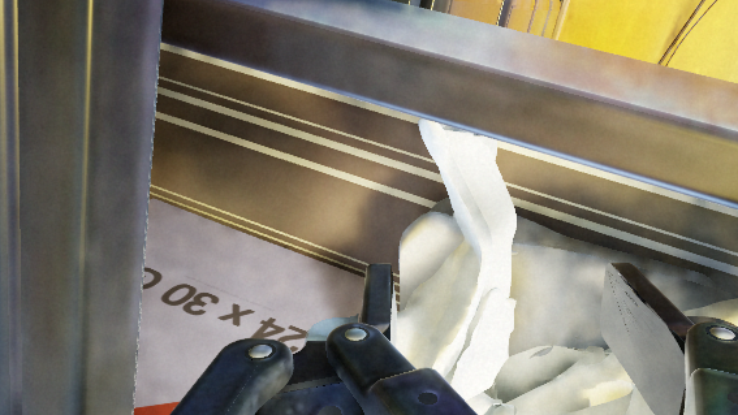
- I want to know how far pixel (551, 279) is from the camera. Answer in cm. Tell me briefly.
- The z-distance from the camera to pixel (551, 279) is 23 cm.
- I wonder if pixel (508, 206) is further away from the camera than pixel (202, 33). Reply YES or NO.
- YES.
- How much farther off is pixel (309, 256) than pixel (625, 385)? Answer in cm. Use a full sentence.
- Along the viewing axis, pixel (309, 256) lies beyond pixel (625, 385) by 12 cm.
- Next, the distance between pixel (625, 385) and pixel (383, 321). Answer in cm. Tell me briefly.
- The 3D distance between pixel (625, 385) and pixel (383, 321) comes to 12 cm.
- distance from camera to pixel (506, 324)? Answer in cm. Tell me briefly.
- The range from the camera to pixel (506, 324) is 22 cm.
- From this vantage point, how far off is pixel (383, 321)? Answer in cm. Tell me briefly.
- The camera sees pixel (383, 321) at a depth of 13 cm.
